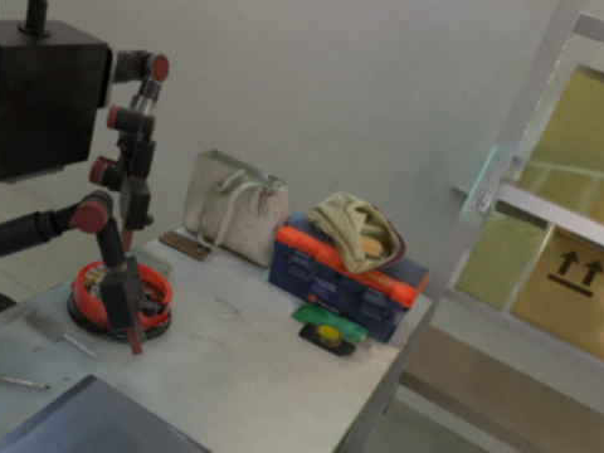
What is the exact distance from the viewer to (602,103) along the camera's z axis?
5.578 feet

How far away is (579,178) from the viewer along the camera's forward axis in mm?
1772

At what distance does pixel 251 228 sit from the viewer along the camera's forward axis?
181.6cm

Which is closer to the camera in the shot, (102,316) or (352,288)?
(102,316)

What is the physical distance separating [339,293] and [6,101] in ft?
3.054

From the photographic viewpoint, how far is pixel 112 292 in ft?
3.733

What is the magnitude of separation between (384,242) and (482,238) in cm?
43.7

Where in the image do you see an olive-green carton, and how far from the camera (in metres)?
(505, 238), 1.895 metres

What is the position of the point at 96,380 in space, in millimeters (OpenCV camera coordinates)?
(-338, 254, 1033)

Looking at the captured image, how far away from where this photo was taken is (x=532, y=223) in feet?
6.118

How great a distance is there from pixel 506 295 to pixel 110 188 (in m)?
1.189

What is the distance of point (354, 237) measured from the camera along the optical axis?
1629mm

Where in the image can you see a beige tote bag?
(232,224)

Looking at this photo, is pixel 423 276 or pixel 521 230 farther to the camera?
pixel 521 230

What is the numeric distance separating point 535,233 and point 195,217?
3.209 ft

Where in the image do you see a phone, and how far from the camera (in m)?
(198,253), 1.787 m

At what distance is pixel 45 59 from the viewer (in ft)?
4.272

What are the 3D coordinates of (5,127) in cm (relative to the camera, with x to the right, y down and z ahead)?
(-61.3, -20.5, 129.0)

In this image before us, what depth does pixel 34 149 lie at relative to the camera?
1389 millimetres

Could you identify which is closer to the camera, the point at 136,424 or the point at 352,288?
the point at 136,424
